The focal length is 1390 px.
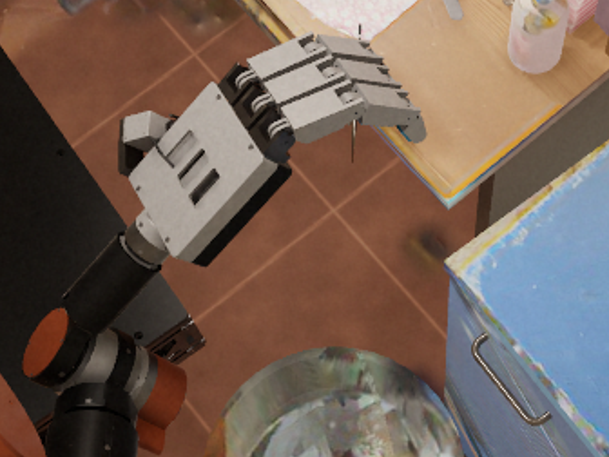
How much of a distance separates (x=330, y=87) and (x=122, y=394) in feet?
1.04

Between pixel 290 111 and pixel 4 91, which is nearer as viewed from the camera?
pixel 290 111

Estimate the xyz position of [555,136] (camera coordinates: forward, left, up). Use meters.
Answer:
(1.311, -0.238, 0.087)

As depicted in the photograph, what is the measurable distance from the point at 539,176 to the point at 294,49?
36.5cm

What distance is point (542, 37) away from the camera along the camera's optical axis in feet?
3.82

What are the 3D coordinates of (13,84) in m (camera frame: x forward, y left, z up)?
(1.695, 0.352, 0.174)

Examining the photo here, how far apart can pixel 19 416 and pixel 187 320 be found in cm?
73.4

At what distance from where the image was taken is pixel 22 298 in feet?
5.27

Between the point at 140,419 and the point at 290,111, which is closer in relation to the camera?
the point at 290,111

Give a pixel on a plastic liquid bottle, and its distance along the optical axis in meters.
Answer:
(550, 26), 1.152 meters

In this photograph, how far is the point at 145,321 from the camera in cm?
158.5

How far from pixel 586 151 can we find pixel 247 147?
487mm

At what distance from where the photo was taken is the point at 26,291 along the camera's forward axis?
1609mm

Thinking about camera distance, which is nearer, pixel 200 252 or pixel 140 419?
pixel 200 252

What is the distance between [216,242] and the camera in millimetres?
1125

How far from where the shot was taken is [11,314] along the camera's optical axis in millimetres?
1601

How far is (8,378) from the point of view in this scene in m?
1.58

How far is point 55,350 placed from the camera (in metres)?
1.18
